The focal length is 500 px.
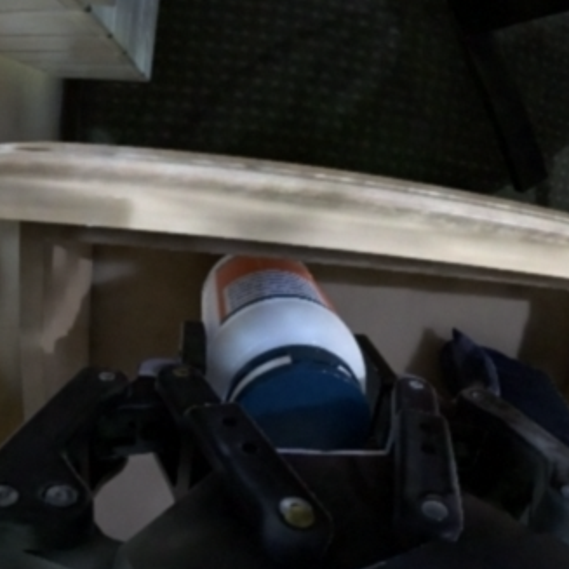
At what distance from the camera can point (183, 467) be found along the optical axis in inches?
4.11

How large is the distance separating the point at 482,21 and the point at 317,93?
0.290 metres

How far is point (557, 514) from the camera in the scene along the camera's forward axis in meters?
0.089

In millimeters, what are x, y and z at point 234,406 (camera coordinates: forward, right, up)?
(104, -10, -26)

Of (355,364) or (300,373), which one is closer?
(300,373)

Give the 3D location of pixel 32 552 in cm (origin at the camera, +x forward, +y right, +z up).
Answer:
(6.7, -4.0, -4.5)

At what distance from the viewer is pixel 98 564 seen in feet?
0.226

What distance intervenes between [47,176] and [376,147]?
756 millimetres

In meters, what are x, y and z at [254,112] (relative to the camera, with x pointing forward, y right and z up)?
(0.755, -0.042, 0.271)

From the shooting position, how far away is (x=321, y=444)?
0.129 metres

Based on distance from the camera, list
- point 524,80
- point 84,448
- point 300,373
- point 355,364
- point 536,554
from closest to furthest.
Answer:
point 536,554 → point 84,448 → point 300,373 → point 355,364 → point 524,80

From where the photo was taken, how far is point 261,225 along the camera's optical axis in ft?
0.423

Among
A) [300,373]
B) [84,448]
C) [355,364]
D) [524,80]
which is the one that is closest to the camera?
[84,448]

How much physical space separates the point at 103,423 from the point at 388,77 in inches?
31.45

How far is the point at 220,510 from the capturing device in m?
0.081

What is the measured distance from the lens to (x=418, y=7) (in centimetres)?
75.2

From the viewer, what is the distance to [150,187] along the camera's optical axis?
12.1 cm

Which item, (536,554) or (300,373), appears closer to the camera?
(536,554)

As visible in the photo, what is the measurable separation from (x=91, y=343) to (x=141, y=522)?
12.8 cm

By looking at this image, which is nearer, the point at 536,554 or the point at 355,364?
the point at 536,554

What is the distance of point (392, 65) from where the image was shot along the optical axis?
77.4 cm

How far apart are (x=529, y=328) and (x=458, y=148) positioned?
62.5 cm

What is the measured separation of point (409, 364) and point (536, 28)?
855 mm
